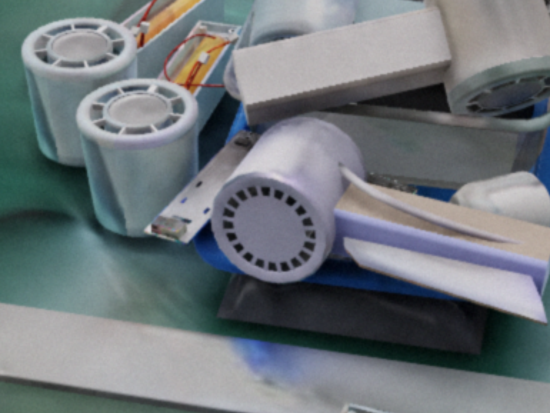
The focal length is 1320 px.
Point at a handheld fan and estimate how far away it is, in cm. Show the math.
Location: (453, 40)
Opposite edges: (250, 125), (549, 17)
Apparent size = √((549 - 250)² + (125 - 17)²) = 318 px
True size ≈ 14.7 cm
Depth = focal length × true size / apparent size = 1320 × 14.7 / 318 = 61.0 cm
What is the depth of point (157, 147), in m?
0.616
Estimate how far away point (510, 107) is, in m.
0.639
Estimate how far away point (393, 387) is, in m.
0.583
